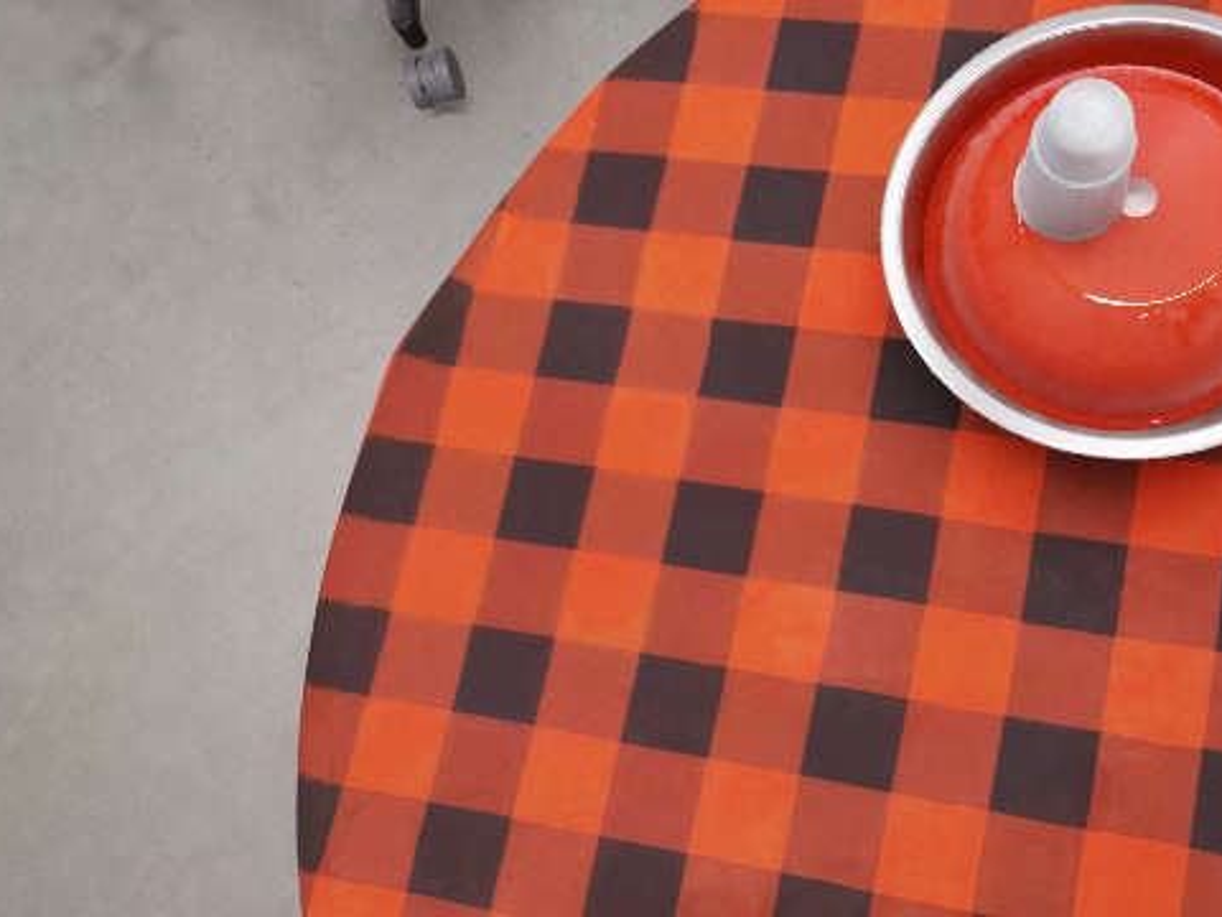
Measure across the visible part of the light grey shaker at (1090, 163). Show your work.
Real size ≈ 3.7 cm
Edges: (1028, 143), (1127, 176)
Size in pixels = √((1127 − 1028)² + (176 − 143)²) = 104 px
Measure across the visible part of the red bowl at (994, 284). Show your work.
Real size ≈ 14.6 cm
Edges: (1120, 64), (1120, 430)
Size in pixels = 430 − 64 = 366 px
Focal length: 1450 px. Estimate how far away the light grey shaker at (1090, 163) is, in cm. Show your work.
Distance from the camera = focal length × real size ÷ size in pixels = 1450 × 3.7 ÷ 104 = 51.6 cm
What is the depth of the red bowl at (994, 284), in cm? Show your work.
Distance from the camera = focal length × real size ÷ size in pixels = 1450 × 14.6 ÷ 366 = 57.8 cm
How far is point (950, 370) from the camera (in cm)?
57.9
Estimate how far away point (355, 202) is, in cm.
160.6
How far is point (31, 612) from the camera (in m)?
1.541
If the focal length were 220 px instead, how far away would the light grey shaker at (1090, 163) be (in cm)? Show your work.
Distance from the camera = focal length × real size ÷ size in pixels = 220 × 3.7 ÷ 104 = 7.8 cm
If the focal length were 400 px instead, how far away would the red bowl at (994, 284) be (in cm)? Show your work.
Distance from the camera = focal length × real size ÷ size in pixels = 400 × 14.6 ÷ 366 = 16.0 cm
